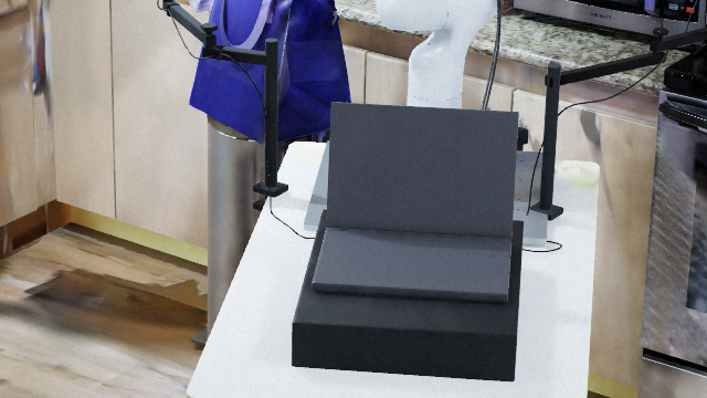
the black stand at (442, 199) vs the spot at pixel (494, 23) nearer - The black stand at (442, 199)
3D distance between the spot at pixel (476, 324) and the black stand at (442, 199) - 0.35m
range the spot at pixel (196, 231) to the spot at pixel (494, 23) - 1.09m
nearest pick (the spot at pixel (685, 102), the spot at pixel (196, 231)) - The spot at pixel (685, 102)
